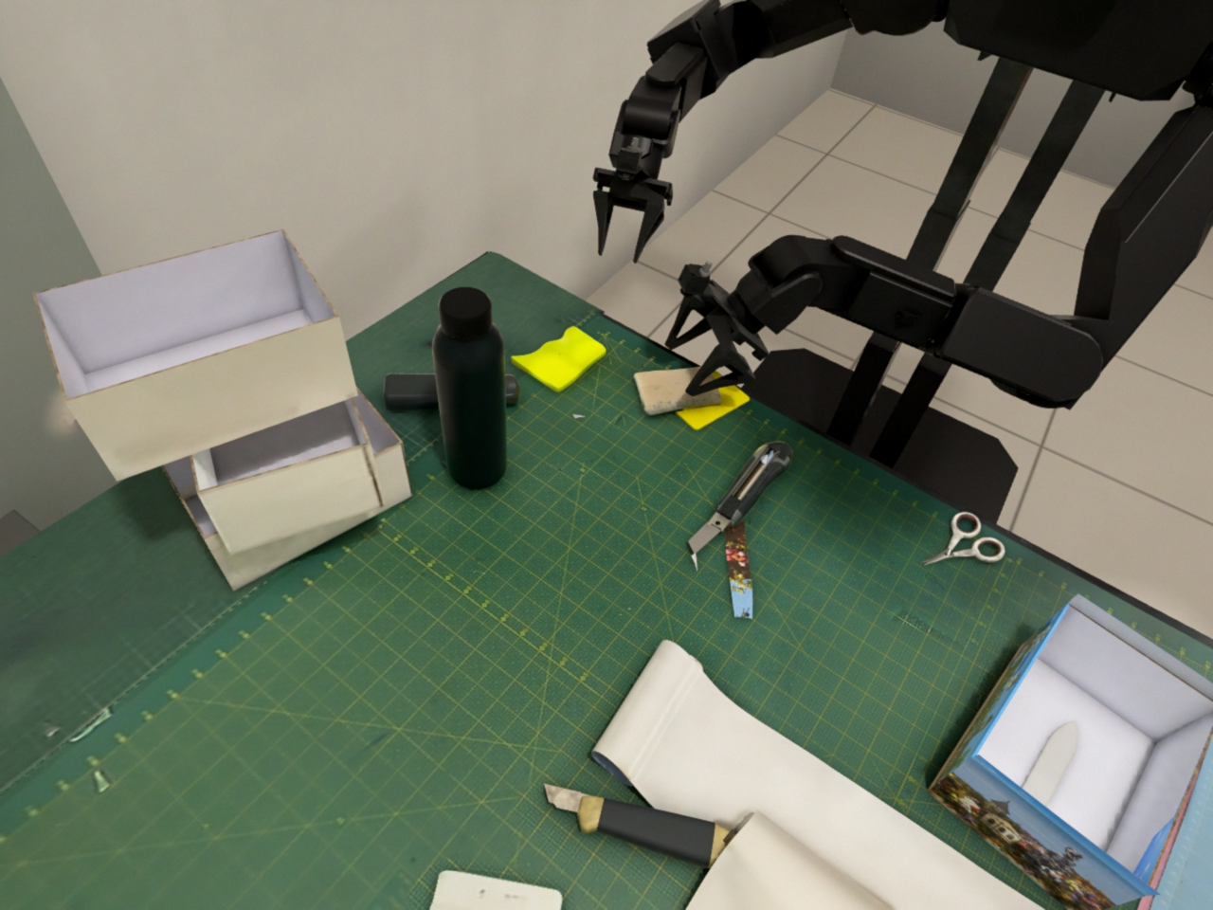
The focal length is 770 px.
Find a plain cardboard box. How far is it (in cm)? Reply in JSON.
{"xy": [161, 390], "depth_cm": 59.1}
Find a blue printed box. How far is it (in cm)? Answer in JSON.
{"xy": [1104, 827], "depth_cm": 69.2}
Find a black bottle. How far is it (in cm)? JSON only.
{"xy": [479, 419], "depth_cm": 78.5}
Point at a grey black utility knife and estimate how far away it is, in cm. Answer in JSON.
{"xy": [776, 461], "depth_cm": 91.4}
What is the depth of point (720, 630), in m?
0.790
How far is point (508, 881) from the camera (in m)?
0.624
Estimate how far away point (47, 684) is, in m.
0.700
